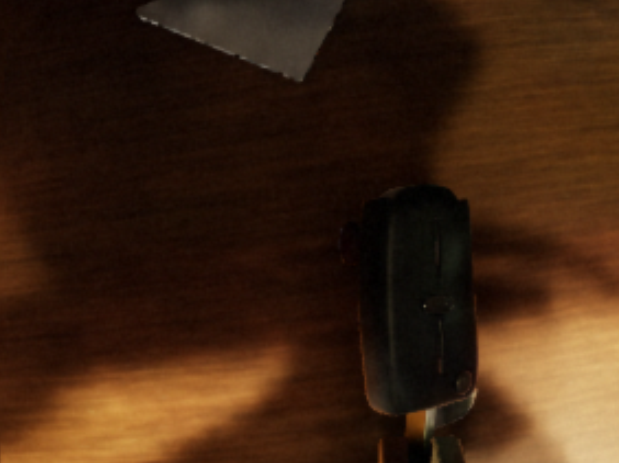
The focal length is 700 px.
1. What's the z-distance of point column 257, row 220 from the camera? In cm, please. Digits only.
21
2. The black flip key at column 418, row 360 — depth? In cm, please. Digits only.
17
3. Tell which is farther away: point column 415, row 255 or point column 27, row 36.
point column 27, row 36
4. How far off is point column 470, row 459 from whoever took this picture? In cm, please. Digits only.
19
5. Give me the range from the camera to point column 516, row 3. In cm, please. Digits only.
23
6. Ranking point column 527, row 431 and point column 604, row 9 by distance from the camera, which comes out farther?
point column 604, row 9
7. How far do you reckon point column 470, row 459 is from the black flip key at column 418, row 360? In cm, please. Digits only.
4
